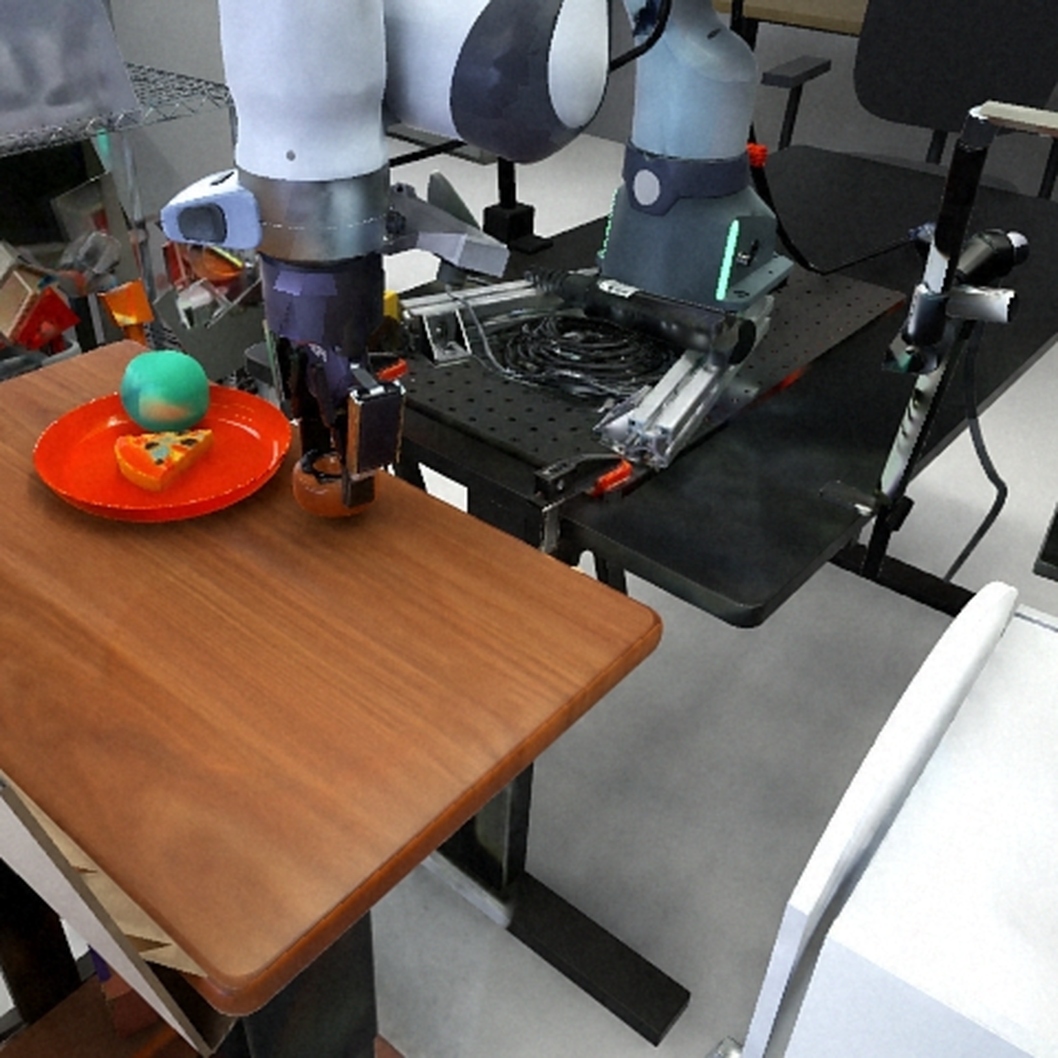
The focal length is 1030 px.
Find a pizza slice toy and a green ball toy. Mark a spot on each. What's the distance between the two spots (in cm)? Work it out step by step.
Pizza slice toy: at (157, 455), depth ≈ 75.3 cm
Green ball toy: at (155, 386), depth ≈ 77.4 cm
Gap in the image plane ≈ 5.4 cm
Depth gap = 77.4 − 75.3 = 2.1 cm
Distance = √(gap in the image plane² + depth gap²) = √(5.4² + 2.1²) = 5.8 cm
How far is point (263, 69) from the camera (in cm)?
53.1
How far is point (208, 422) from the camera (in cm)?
83.3
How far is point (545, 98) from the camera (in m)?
0.55
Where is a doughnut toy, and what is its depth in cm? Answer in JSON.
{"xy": [309, 472], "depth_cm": 70.5}
